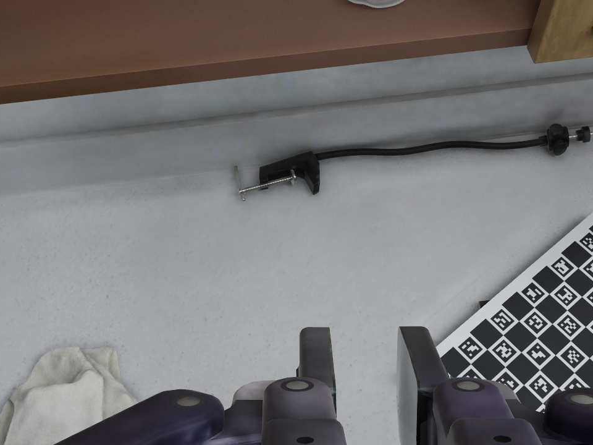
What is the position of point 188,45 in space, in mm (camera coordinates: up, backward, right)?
(131, -603, -80)

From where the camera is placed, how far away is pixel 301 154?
1.179m

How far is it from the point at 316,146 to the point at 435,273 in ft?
0.836

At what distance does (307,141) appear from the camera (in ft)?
3.841

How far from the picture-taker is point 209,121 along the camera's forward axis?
3.645 feet

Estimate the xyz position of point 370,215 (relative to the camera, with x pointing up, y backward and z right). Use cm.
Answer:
(1.0, -114.7, 10.5)

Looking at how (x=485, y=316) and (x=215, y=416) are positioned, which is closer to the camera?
(x=215, y=416)

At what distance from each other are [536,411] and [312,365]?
4.3 cm

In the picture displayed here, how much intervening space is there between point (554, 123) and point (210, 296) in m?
0.561

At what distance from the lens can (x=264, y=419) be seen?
0.131 meters

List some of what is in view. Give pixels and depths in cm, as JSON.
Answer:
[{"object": "black flexible strip", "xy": [267, 177], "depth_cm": 115.7}]

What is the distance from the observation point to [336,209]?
1.153 m

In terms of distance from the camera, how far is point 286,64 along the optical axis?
606 millimetres

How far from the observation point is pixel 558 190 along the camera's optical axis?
1.173 metres

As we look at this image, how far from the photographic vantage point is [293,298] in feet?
3.511

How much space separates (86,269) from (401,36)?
638mm

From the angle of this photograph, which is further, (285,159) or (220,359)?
(285,159)
